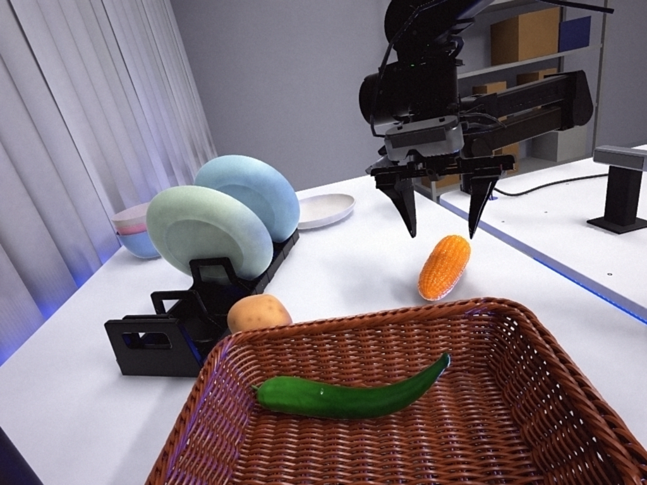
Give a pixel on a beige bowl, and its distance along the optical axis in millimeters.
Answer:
[140, 211], 892 millimeters

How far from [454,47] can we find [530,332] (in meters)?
0.327

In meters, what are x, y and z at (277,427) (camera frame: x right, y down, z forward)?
(-0.041, 0.162, 0.318)

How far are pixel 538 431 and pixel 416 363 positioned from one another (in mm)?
107

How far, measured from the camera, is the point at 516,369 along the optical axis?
296 mm

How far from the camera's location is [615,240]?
52.3cm

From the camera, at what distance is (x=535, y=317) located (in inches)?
11.77

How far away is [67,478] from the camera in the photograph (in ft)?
1.069

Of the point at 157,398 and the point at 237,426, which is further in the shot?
the point at 157,398

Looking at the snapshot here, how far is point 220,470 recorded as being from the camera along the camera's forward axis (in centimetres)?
27.4

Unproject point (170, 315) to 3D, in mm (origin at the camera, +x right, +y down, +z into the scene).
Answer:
(-170, 81, 402)

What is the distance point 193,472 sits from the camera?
0.256 metres

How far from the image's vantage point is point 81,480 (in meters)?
0.321

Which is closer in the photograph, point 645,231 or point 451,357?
point 451,357

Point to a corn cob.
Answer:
(442, 273)

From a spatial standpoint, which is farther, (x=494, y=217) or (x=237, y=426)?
(x=494, y=217)

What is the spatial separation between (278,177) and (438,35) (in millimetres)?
327

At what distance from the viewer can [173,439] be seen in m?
0.257

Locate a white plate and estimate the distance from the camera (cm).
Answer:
(327,209), 88.7 cm

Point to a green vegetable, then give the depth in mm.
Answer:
(392, 396), 288 mm

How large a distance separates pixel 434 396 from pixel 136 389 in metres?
0.333

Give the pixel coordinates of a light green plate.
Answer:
[190,218]
